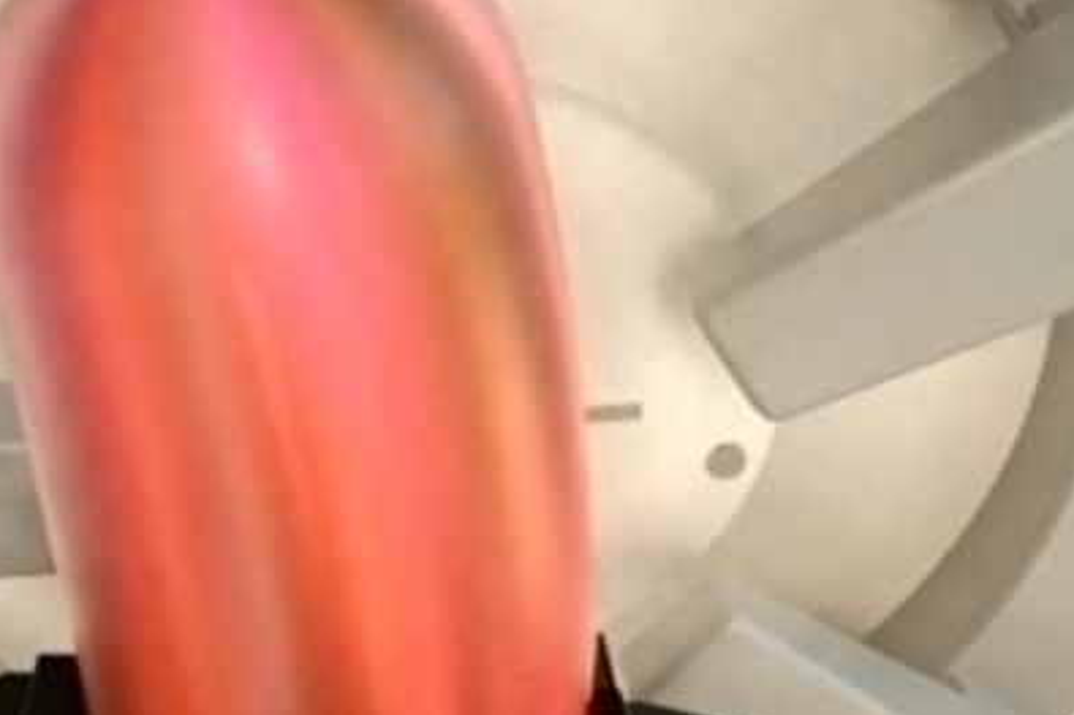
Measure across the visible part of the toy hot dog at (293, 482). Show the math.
Real size ≈ 2.5 cm
Opposite edges: (46, 521), (587, 436)
Size in the image = √((587 − 46)² + (521 − 436)²) = 548 px
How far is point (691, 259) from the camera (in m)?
0.135
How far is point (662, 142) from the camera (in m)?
0.136
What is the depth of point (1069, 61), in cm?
11.7
